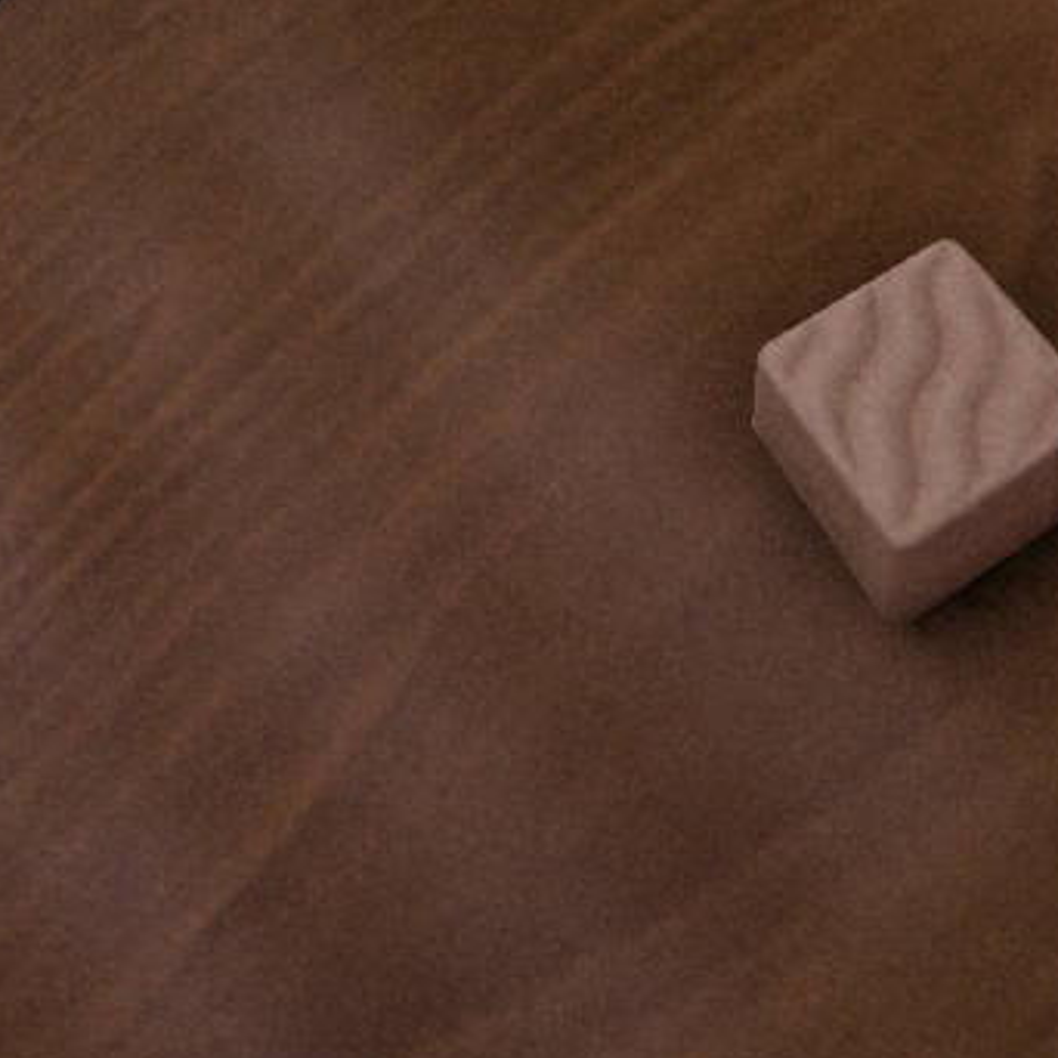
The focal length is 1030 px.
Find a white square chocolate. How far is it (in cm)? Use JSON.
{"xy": [858, 400], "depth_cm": 9.1}
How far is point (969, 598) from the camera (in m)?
0.099
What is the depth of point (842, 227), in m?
0.118
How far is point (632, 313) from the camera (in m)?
0.120
